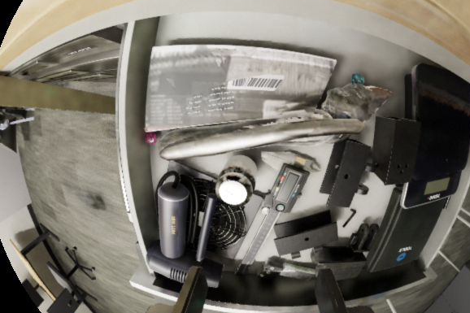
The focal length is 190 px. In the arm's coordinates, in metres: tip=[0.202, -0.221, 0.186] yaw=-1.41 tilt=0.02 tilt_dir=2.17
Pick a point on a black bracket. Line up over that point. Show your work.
Black bracket: at (353, 161)
Spot straight below the gripper: (262, 179)
Error right in the picture: about 0.098 m
Error up in the picture: about 0.033 m
Picture right, in the arm's axes = (cos(yaw), sin(yaw)) = (cos(-1.41), sin(-1.41)) = (0.160, -0.987)
Picture up, in the arm's axes = (-sin(yaw), cos(yaw)) = (0.987, 0.160)
Move = error right * picture right + error up * picture up = 0.098 * (0.160, -0.987) + 0.033 * (0.987, 0.160) = (0.048, -0.091) m
Goal = tip + move = (0.202, -0.221) + (0.048, -0.091) = (0.250, -0.312) m
Length of the move = sqrt(0.048^2 + (-0.091)^2) = 0.103 m
Lined up before the move (within 0.02 m)? 0.103 >= 0.02, so no
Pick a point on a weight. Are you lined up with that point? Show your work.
Weight: at (241, 189)
Spot straight below the gripper: (262, 179)
Error right in the picture: about -0.018 m
Error up in the picture: about 0.017 m (measured parallel to the ground, though from here the point appears below the landing spot)
Picture right, in the arm's axes = (cos(yaw), sin(yaw)) = (cos(-1.41), sin(-1.41)) = (0.160, -0.987)
Picture up, in the arm's axes = (-sin(yaw), cos(yaw)) = (0.987, 0.160)
Move = error right * picture right + error up * picture up = -0.018 * (0.160, -0.987) + 0.017 * (0.987, 0.160) = (0.014, 0.020) m
Goal = tip + move = (0.202, -0.221) + (0.014, 0.020) = (0.216, -0.201) m
Length of the move = sqrt(0.014^2 + 0.020^2) = 0.024 m
Lined up (within 0.02 m)? 0.024 >= 0.02, so no
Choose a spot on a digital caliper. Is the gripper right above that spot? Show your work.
Digital caliper: at (292, 167)
Spot straight below the gripper: (262, 179)
Error right in the picture: about 0.034 m
Error up in the picture: about 0.018 m
Picture right, in the arm's axes = (cos(yaw), sin(yaw)) = (cos(-1.41), sin(-1.41)) = (0.160, -0.987)
Picture up, in the arm's axes = (-sin(yaw), cos(yaw)) = (0.987, 0.160)
Move = error right * picture right + error up * picture up = 0.034 * (0.160, -0.987) + 0.018 * (0.987, 0.160) = (0.023, -0.031) m
Goal = tip + move = (0.202, -0.221) + (0.023, -0.031) = (0.225, -0.252) m
Length of the move = sqrt(0.023^2 + (-0.031)^2) = 0.039 m
Lined up (within 0.02 m)? 0.039 >= 0.02, so no
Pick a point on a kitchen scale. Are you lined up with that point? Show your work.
Kitchen scale: at (445, 89)
Spot straight below the gripper: (262, 179)
Error right in the picture: about 0.244 m
Error up in the picture: about 0.125 m
Picture right, in the arm's axes = (cos(yaw), sin(yaw)) = (cos(-1.41), sin(-1.41)) = (0.160, -0.987)
Picture up, in the arm's axes = (-sin(yaw), cos(yaw)) = (0.987, 0.160)
Move = error right * picture right + error up * picture up = 0.244 * (0.160, -0.987) + 0.125 * (0.987, 0.160) = (0.162, -0.221) m
Goal = tip + move = (0.202, -0.221) + (0.162, -0.221) = (0.364, -0.442) m
Length of the move = sqrt(0.162^2 + (-0.221)^2) = 0.274 m
Lined up (within 0.02 m)? 0.274 >= 0.02, so no
